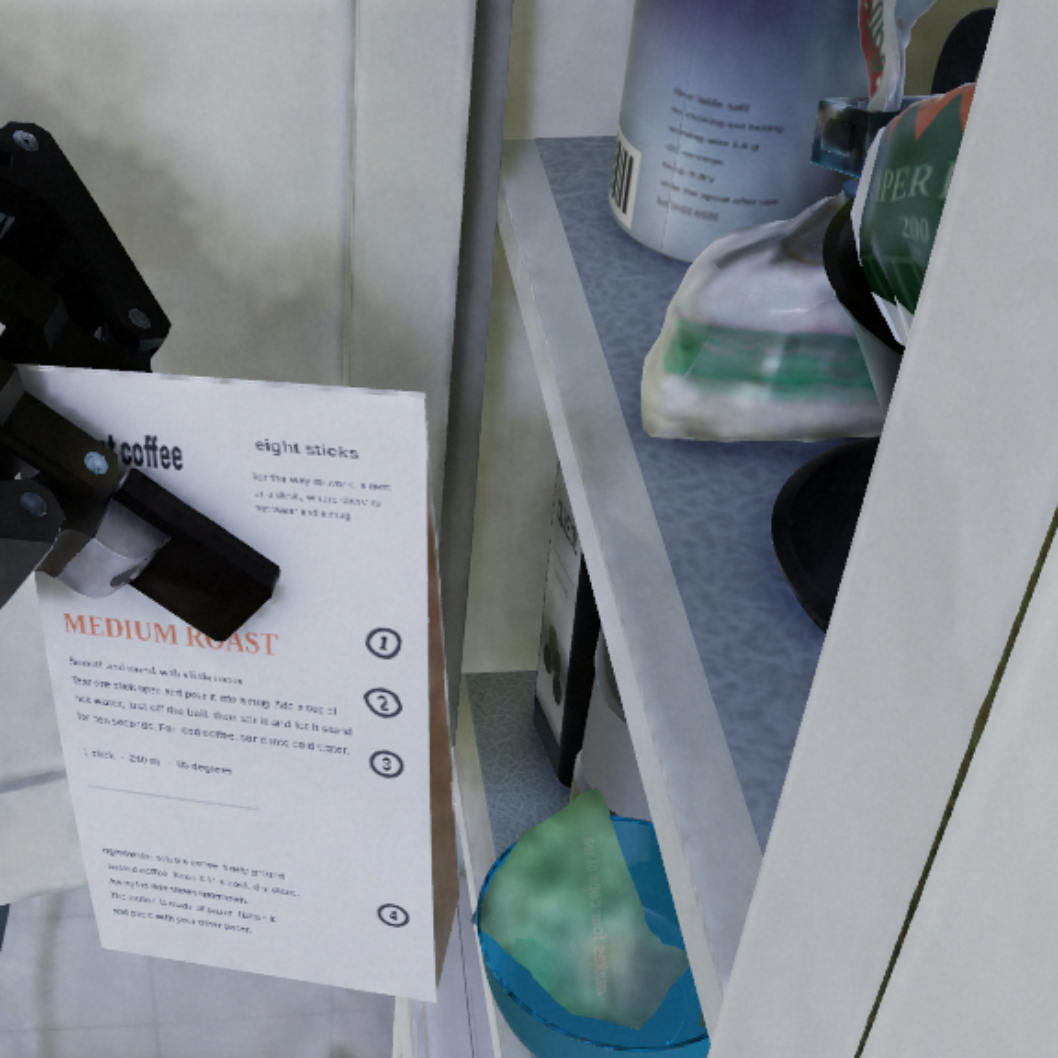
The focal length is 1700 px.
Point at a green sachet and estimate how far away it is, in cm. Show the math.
Position in the image: (566, 882)
Endpoints: (520, 839), (670, 986)
Apparent size = sqrt((670 - 520)^2 + (986 - 839)^2) = 210 px
Physical size: about 8.8 cm
Depth = focal length * physical size / apparent size = 1700 * 8.8 / 210 = 71.2 cm
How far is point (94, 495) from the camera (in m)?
0.320
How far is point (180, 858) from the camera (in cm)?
38.9
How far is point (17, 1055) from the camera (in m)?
1.042
